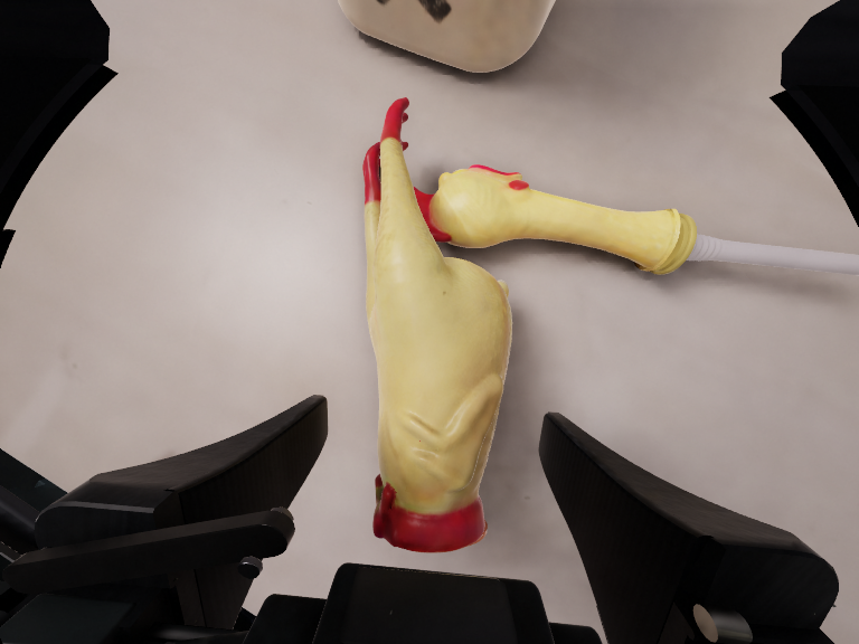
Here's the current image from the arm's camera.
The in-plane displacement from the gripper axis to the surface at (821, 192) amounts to 25.6cm to the right and 11.1cm up.
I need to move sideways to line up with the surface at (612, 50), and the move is 12.6cm to the right.
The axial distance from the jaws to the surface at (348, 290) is 7.9cm.
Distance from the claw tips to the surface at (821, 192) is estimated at 29.9cm.
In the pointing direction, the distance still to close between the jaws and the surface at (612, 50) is 14.6cm.
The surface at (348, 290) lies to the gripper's left.
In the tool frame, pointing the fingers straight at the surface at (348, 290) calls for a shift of 6.1cm to the left and 4.8cm up.
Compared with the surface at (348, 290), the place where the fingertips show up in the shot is lower.
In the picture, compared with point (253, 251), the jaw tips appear lower.
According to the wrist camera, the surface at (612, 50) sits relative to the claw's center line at 21.6cm up.
